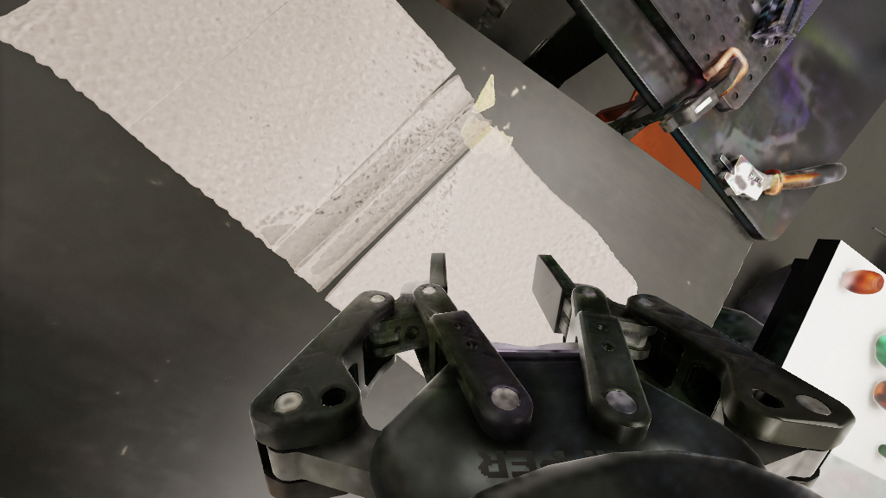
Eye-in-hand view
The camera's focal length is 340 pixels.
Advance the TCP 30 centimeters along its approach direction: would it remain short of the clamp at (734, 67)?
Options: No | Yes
No
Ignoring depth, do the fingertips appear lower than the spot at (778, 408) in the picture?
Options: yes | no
no
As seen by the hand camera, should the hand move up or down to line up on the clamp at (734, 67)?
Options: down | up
up
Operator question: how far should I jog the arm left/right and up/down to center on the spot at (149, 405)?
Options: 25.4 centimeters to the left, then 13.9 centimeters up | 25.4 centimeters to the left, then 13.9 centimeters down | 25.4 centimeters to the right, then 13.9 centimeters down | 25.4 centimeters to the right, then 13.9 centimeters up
25.4 centimeters to the left, then 13.9 centimeters down
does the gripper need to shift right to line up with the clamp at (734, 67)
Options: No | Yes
Yes
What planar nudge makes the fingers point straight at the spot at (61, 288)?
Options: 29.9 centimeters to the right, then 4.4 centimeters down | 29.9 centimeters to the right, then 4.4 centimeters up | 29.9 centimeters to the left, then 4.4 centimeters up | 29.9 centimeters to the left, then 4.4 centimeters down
29.9 centimeters to the left, then 4.4 centimeters down
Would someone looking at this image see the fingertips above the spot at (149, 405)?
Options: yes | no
yes
